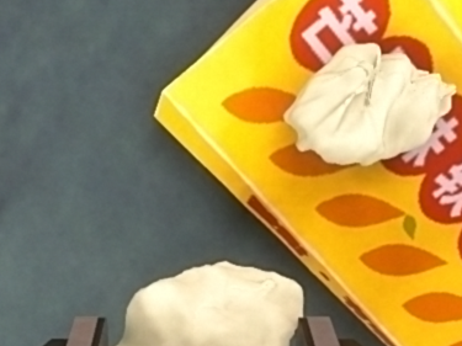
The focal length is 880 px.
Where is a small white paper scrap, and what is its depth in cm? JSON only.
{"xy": [378, 94], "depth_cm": 21.0}
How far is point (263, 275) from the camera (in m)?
0.192
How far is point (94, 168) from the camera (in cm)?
25.7
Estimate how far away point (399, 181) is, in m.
0.236
